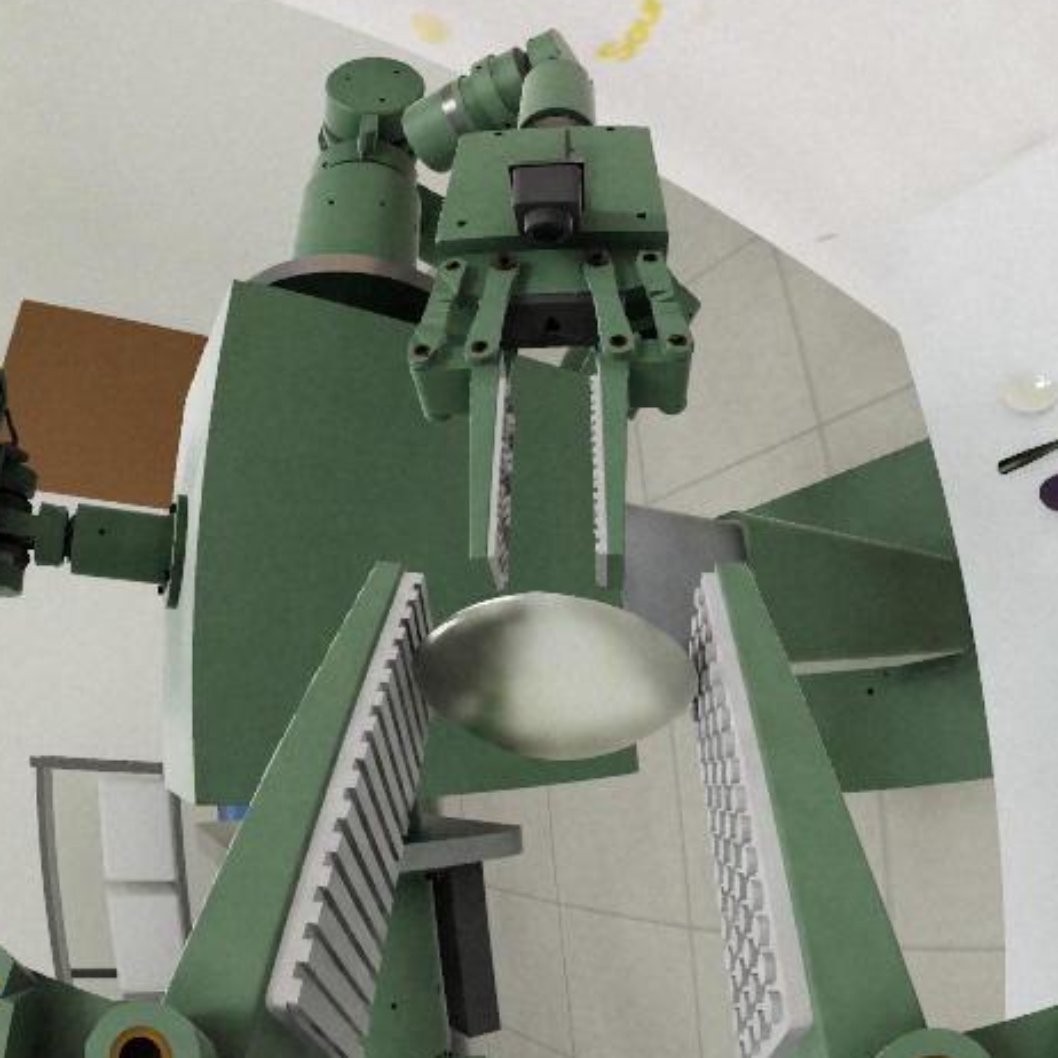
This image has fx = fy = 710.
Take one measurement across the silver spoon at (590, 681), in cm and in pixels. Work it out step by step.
Real size ≈ 3.9 cm
Endpoints: (412, 656), (693, 696)
Apparent size = √((693 - 412)² + (696 - 656)²) = 284 px
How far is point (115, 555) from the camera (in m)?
0.343
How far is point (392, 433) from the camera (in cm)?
41.3
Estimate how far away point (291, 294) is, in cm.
39.2
